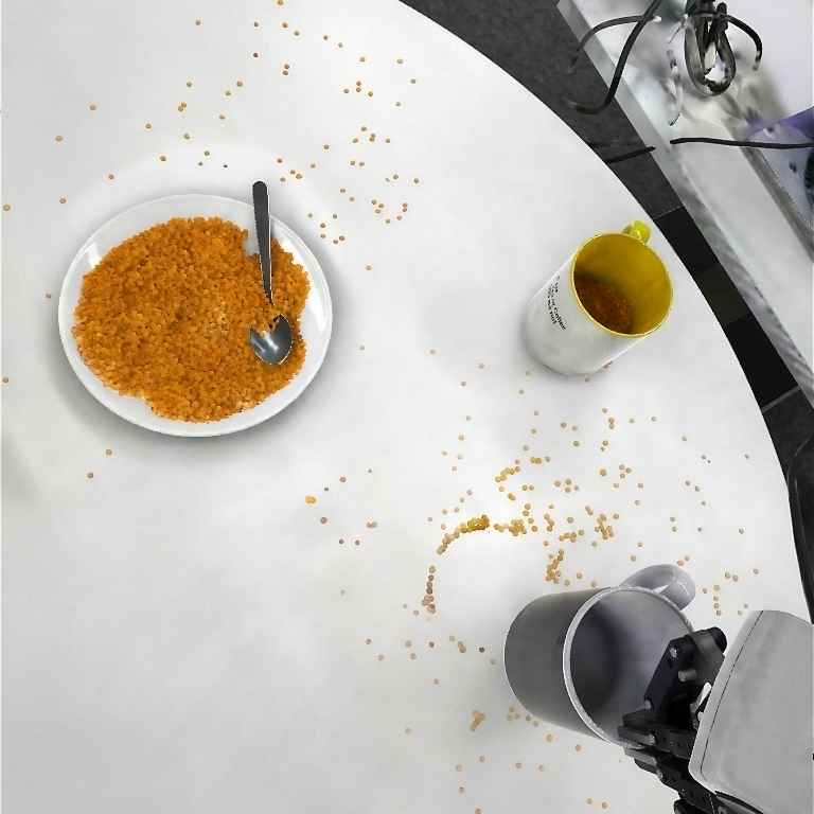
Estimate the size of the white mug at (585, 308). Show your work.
True span ≈ 12.1 cm
Edges: (528, 348), (660, 258)
Apparent span = √((660 - 528)² + (348 - 258)²) = 160 px
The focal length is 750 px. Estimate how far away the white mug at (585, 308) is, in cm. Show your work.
Depth = focal length × true span / apparent span = 750 × 12.1 / 160 = 56.7 cm
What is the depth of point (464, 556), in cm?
56.5
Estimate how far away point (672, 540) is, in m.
0.609
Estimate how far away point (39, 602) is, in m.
0.491
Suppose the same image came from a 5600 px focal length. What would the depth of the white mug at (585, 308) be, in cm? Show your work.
Depth = focal length × true span / apparent span = 5600 × 12.1 / 160 = 423.5 cm
